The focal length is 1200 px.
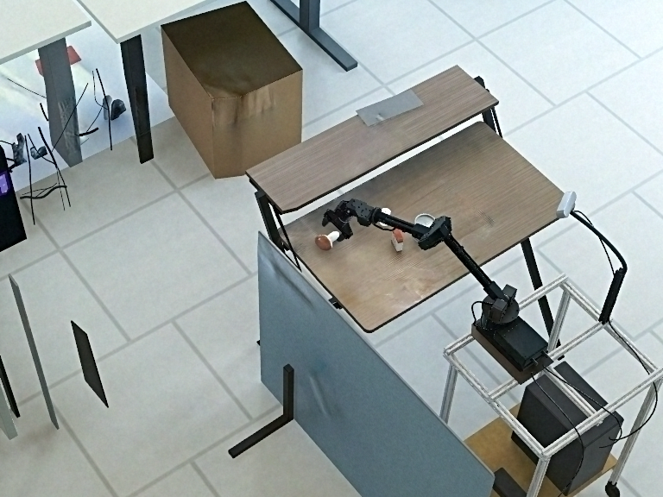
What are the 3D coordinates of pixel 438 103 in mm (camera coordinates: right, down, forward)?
(329, -445, 3673)

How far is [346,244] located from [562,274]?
2.052ft

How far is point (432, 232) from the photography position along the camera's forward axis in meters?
3.130

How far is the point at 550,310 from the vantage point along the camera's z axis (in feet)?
13.315

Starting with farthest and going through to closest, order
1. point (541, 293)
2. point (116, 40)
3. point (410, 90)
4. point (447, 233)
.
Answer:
point (116, 40) > point (410, 90) > point (541, 293) > point (447, 233)

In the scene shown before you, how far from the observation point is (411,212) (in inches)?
140.21

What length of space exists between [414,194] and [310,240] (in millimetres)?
363

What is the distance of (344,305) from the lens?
333.9cm

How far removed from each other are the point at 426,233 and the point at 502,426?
2.884 feet

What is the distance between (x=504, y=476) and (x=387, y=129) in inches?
43.19

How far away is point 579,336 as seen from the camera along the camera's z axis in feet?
10.875

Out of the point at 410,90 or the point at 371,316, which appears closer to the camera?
the point at 371,316

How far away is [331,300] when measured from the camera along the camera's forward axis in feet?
13.471

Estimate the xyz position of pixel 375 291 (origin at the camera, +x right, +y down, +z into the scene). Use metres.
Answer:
(0.125, 0.120, 3.375)

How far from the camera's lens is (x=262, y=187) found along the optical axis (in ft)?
11.268

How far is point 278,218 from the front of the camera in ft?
11.196

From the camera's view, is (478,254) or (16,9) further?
(16,9)

